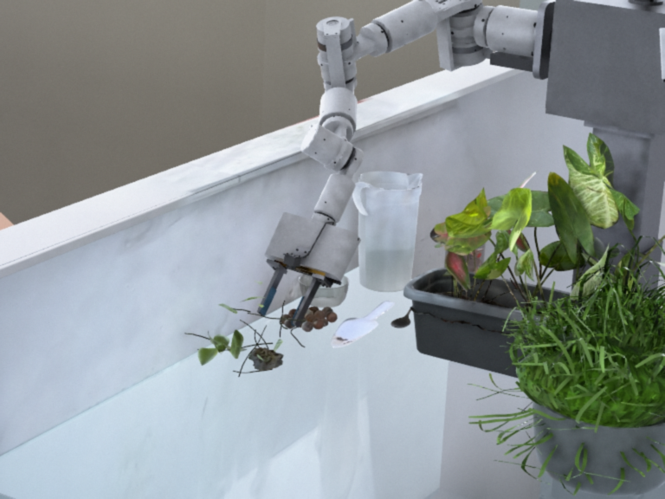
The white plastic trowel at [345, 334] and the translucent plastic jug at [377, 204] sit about 0.31 metres from each other.
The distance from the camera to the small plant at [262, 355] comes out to 2.82 metres.
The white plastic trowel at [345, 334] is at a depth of 3.00 metres.
